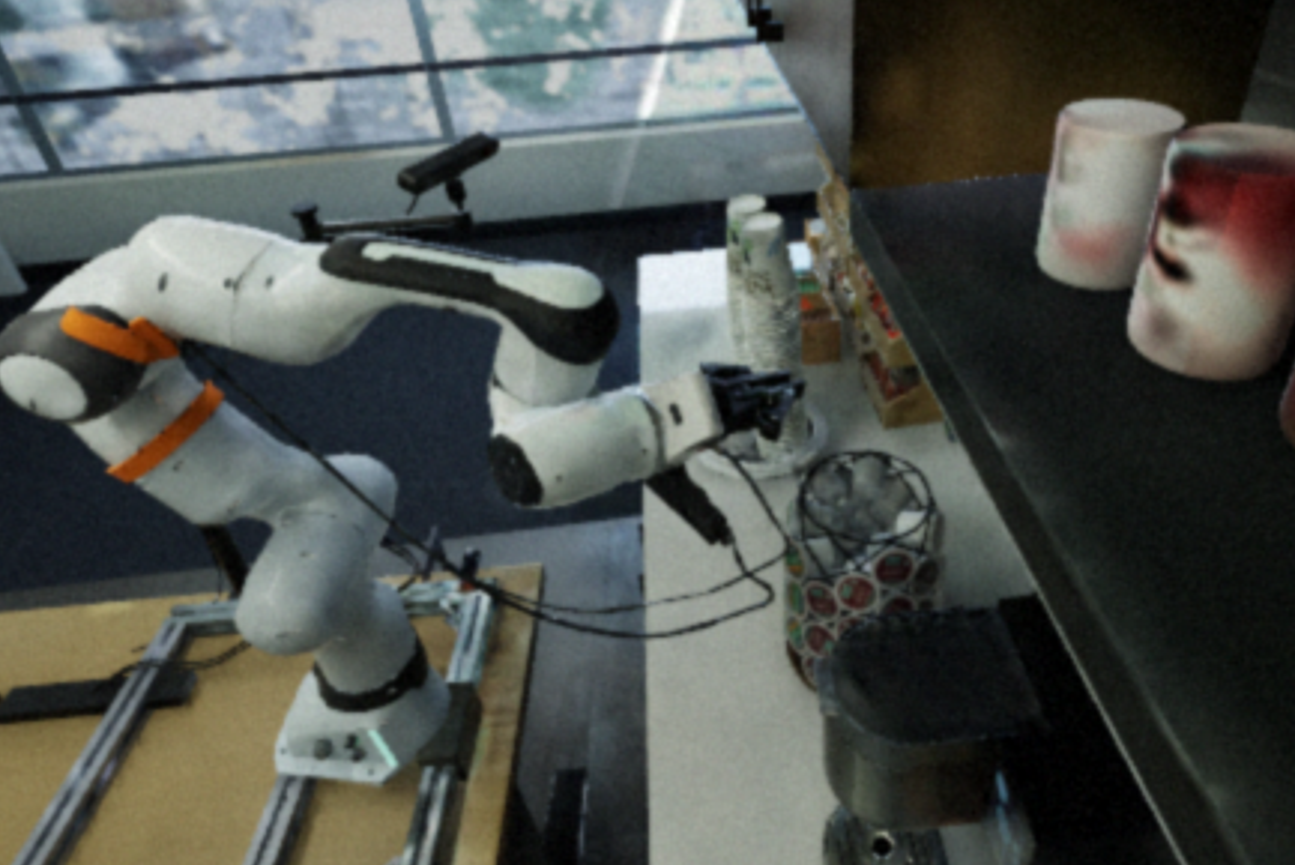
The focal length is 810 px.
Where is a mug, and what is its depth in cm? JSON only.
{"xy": [1236, 249], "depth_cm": 41.2}
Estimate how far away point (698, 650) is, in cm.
107.3
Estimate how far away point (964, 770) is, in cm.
63.8
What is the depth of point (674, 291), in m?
1.896
